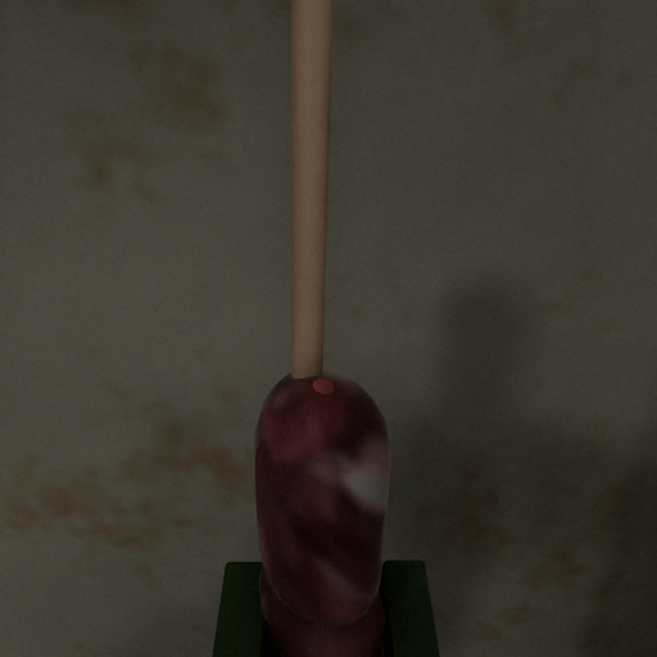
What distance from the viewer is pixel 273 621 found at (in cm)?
9.2

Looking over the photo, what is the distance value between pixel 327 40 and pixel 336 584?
6.4cm

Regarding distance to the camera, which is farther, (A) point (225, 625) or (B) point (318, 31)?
(A) point (225, 625)

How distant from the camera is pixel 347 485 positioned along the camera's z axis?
72mm

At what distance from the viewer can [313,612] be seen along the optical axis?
0.08 metres

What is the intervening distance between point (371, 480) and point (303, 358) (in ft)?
0.06

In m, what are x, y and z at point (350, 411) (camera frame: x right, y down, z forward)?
(0.003, 0.010, 0.076)

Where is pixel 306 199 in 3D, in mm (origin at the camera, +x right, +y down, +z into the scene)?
(-2, -14, 69)

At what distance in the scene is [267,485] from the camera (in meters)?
0.08

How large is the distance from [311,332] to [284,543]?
2.7 centimetres

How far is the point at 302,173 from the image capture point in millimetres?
67

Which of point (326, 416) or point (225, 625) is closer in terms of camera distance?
point (326, 416)

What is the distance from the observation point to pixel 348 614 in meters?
0.08

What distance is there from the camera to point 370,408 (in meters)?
0.08

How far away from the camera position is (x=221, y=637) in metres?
0.09
